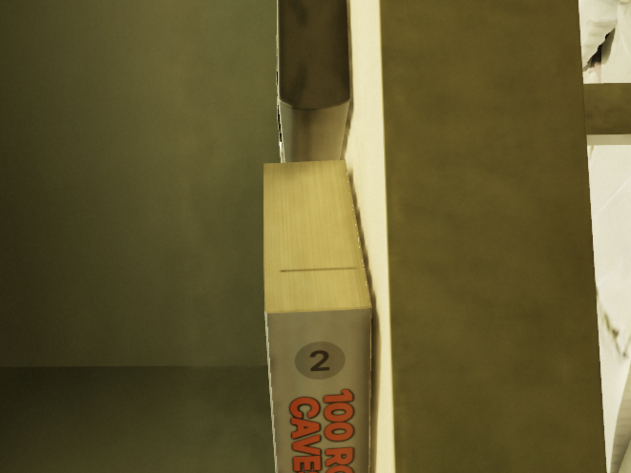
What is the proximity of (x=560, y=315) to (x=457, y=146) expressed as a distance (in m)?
0.046

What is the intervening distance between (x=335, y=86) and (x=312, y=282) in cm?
8.9

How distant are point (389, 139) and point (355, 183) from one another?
0.084m

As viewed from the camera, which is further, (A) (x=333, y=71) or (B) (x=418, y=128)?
(A) (x=333, y=71)

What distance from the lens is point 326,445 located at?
215 millimetres

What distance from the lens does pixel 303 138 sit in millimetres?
295

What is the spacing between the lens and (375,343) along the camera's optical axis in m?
0.199

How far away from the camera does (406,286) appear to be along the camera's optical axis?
0.170 m

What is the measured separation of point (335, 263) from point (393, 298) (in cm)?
4.8

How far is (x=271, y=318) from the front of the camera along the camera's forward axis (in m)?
0.194

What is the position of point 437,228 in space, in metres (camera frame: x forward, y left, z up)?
(0.171, -0.029, 0.002)

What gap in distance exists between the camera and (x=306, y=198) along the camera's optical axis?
0.255m

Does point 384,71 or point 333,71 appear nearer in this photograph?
point 384,71

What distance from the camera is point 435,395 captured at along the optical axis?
6.60 inches

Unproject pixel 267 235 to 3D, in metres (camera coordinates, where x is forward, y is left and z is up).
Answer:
(0.232, 0.015, 0.000)

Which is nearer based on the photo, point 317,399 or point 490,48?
point 490,48

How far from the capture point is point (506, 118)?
0.173m
